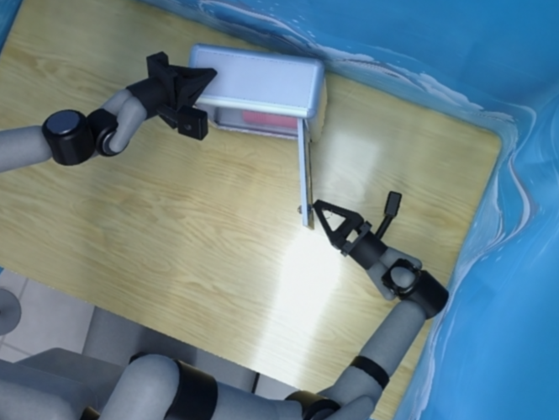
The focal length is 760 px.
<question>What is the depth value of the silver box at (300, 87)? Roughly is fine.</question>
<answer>1.2 metres</answer>
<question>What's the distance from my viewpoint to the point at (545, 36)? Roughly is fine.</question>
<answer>0.7 metres</answer>
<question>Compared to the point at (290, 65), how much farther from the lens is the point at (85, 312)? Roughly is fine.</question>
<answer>1.1 metres</answer>
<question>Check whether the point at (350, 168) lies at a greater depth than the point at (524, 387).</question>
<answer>yep</answer>
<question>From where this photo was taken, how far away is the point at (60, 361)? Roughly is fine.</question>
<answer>1.2 metres</answer>
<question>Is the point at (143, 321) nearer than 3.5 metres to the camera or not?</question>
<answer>yep</answer>
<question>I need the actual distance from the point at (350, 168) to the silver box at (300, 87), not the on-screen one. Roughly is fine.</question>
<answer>0.3 metres</answer>
